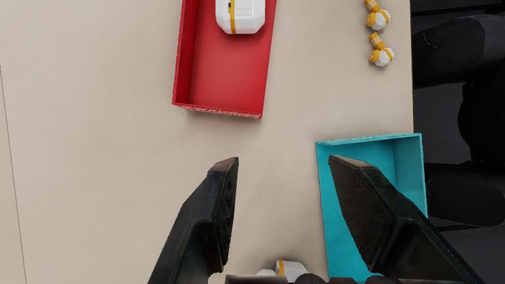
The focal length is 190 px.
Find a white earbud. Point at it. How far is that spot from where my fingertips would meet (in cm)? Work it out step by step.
Where the fingertips would meet: pixel (283, 157), depth ≈ 10.8 cm
White earbud: pixel (379, 20), depth ≈ 17.0 cm
Ahead = object depth - fingertip depth = 17.0 - 10.8 = 6.2 cm
Right of the fingertips ≈ 9.6 cm
Down from the fingertips ≈ -11.7 cm
Distance = √(ahead² + right² + down²) = √(6.2² + 9.6² + (-11.7)²) = 16.4 cm
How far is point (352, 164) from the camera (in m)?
0.080
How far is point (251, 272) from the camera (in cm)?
19.5
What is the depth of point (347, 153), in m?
0.186
